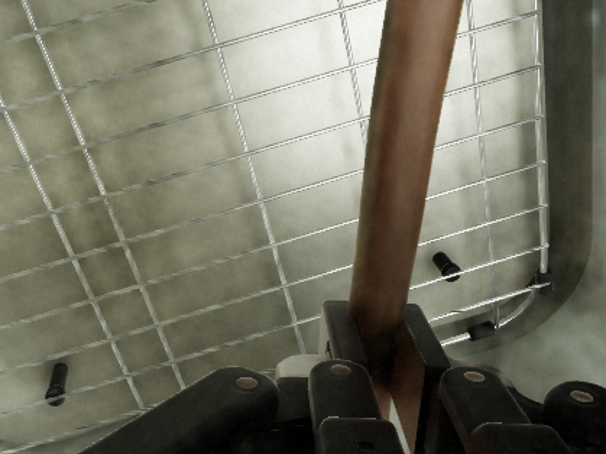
From the lens, the spot at (381, 396) is about 16.6 cm away.
Seen from the camera, the spot at (32, 185) lies at a depth of 33.8 cm.
The picture puts the brown wooden spoon at pixel (425, 20) at a depth of 12.9 cm.
The distance between the lens and the spot at (75, 376) is 39.3 cm.
Measured from the camera, the spot at (556, 391) sits behind the spot at (344, 435) by 2.6 cm.
As the crow flies, the brown wooden spoon at pixel (425, 20) to the spot at (32, 185) is 26.7 cm.
In this image, the depth of the spot at (593, 344) is roughly 38.7 cm.
